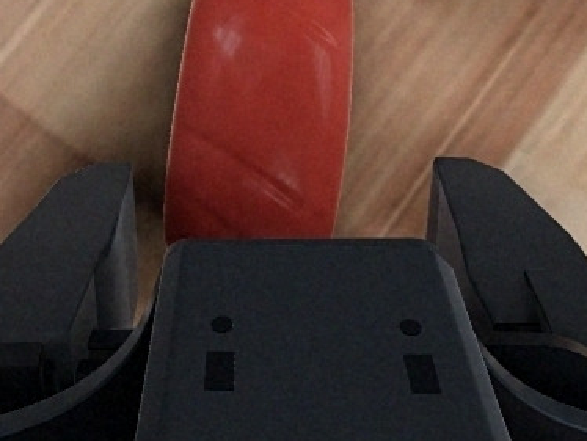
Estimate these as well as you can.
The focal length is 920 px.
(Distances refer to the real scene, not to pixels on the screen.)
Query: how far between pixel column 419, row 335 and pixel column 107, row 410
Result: Best guess: 0.037 meters.
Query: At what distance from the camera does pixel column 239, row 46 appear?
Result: Around 0.145 meters.
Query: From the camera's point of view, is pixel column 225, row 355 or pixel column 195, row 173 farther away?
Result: Farther: pixel column 195, row 173
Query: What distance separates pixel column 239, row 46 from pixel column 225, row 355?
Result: Straight line: 0.081 meters.
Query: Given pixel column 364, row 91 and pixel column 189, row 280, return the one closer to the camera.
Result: Closer: pixel column 189, row 280
